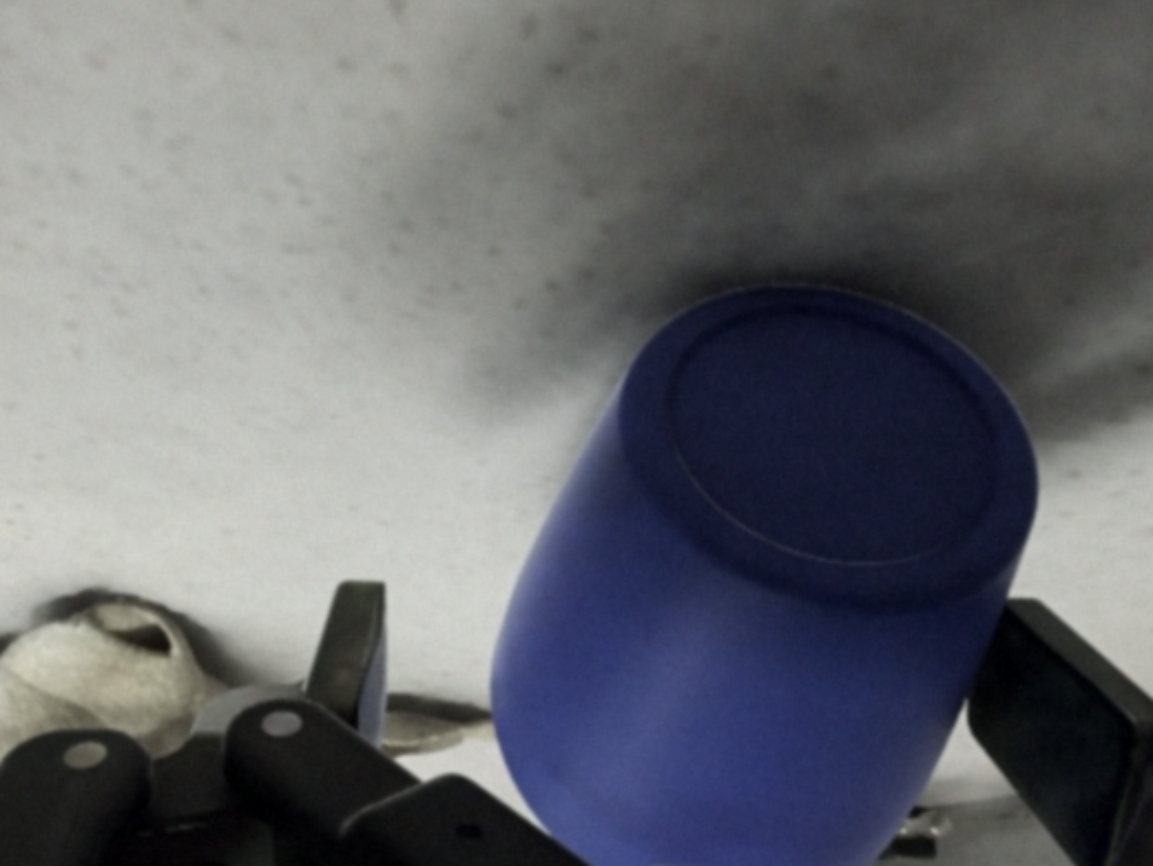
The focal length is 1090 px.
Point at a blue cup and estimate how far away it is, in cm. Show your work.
Position in the image: (709, 674)
Opposite edges: (557, 495), (966, 699)
Apparent size = √((966 − 557)² + (699 − 495)²) = 457 px
True size ≈ 5.9 cm
Depth = focal length × true size ÷ apparent size = 1090 × 5.9 ÷ 457 = 14.1 cm
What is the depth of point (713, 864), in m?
0.16
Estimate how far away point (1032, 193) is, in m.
0.13
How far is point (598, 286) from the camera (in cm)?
15.2
